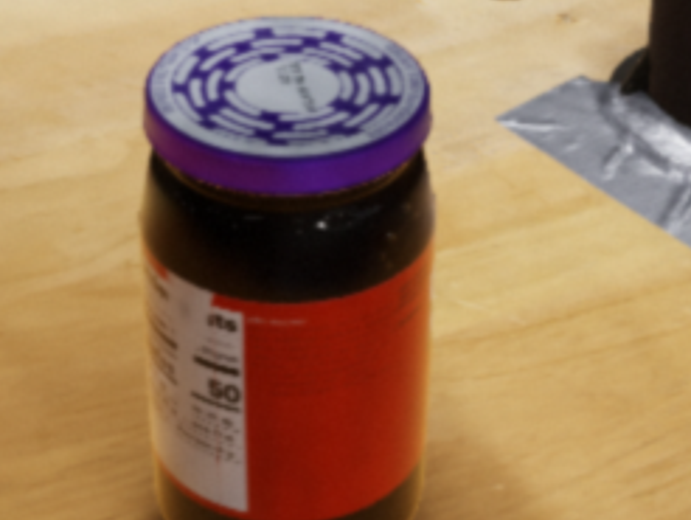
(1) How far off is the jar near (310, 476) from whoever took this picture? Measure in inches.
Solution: 16.6 inches
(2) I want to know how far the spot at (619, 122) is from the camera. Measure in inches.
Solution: 24.5 inches
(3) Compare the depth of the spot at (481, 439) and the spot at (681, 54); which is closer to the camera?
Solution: the spot at (481, 439)
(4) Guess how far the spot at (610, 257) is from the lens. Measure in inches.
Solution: 22.2 inches
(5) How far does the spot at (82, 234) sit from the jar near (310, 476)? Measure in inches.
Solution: 7.0 inches
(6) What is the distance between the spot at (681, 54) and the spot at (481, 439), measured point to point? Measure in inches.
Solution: 7.1 inches
